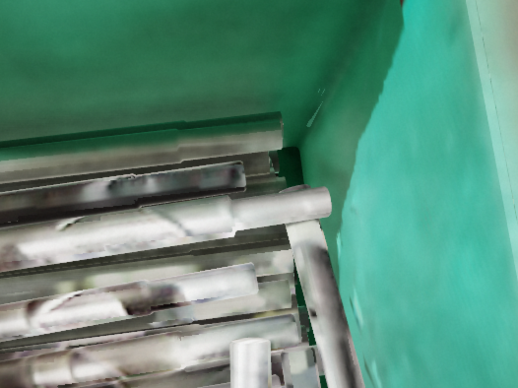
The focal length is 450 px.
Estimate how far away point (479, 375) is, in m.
0.082
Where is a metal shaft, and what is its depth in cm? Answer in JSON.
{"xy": [63, 310], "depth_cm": 13.3}
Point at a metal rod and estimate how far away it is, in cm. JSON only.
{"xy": [348, 372], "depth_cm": 13.2}
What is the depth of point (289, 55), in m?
0.128
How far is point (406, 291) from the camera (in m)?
0.109
